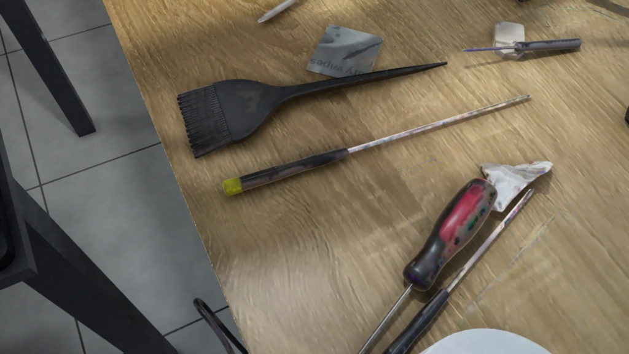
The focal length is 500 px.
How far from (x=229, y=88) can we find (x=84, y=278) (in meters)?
0.281

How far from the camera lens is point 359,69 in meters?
0.381

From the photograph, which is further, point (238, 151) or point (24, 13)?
point (24, 13)

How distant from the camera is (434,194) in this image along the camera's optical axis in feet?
1.089

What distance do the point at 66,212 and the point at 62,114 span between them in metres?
0.282

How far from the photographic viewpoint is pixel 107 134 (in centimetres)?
123.9

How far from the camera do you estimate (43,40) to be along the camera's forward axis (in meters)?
0.977

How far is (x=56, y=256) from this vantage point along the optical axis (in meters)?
0.452

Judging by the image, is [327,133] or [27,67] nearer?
[327,133]

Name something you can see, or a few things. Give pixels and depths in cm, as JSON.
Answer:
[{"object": "small black screwdriver", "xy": [569, 42], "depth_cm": 39.5}, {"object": "black cable", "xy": [218, 324], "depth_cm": 32.4}, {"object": "black long handled brush", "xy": [221, 110], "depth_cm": 35.2}, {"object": "long thin screwdriver", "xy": [424, 311], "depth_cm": 28.3}, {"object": "white tissue", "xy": [524, 174], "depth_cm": 32.8}, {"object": "silver dry wipes packet", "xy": [347, 53], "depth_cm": 38.8}]

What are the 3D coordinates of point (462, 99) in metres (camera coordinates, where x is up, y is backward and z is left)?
(0.057, -0.374, -0.110)

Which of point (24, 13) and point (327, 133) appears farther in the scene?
point (24, 13)

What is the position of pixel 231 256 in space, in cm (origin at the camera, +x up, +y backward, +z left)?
(-4.8, -30.4, 5.0)

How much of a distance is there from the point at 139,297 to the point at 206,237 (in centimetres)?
81.6

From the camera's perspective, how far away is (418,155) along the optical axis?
0.347 meters

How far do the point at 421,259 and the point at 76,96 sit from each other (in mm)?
1053

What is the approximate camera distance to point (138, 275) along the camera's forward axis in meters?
1.063

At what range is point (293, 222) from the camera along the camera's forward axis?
317 millimetres
